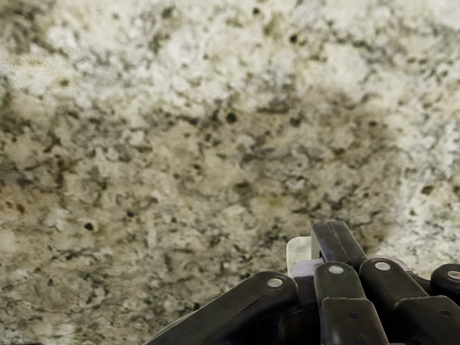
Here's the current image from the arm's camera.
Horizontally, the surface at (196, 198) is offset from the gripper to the left.
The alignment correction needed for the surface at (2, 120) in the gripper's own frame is 17 cm to the left and 4 cm up.
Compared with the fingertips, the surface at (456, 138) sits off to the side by 9 cm to the right.
